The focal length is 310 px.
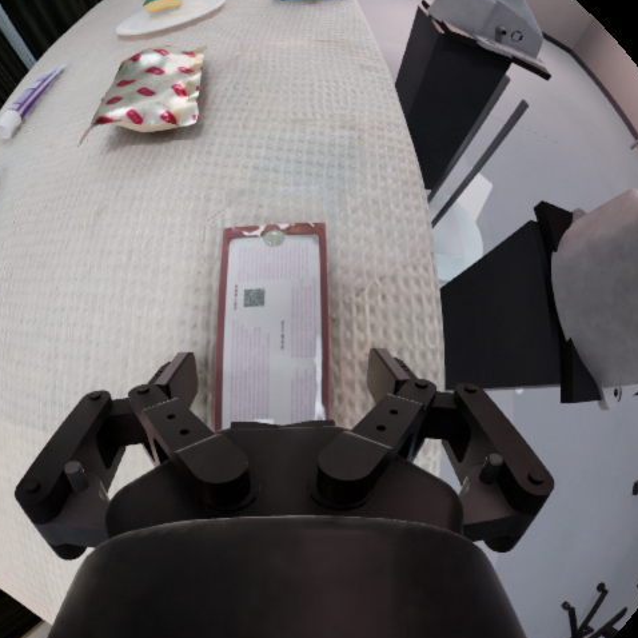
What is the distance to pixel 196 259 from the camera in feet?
0.60

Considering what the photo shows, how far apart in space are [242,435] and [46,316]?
0.657ft

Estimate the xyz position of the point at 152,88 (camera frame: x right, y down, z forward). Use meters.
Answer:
(-0.127, -0.193, 0.178)

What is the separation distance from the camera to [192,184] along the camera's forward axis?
7.73 inches

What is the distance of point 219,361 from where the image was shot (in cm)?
14.6

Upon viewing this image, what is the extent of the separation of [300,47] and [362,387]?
0.35 m

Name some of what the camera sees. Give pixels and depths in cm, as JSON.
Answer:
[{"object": "yellow green sponge", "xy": [167, 6], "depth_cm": 26.8}, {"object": "foil packet", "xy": [155, 80], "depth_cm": 18.0}, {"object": "white plate", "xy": [208, 2], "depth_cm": 28.5}]

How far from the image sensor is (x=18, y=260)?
171mm

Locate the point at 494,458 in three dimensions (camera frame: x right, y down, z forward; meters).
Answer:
(0.047, 0.035, 0.067)

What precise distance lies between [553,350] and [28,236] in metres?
0.45

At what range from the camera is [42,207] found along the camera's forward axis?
184mm

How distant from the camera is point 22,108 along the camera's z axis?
197mm

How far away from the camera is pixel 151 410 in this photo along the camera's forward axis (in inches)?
2.99

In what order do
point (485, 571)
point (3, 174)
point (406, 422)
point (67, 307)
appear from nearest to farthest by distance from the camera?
1. point (485, 571)
2. point (406, 422)
3. point (67, 307)
4. point (3, 174)

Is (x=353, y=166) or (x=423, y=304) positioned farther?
(x=353, y=166)

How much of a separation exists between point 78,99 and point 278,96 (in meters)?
0.25

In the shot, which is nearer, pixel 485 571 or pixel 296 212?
pixel 485 571

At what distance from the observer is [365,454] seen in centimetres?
6.1
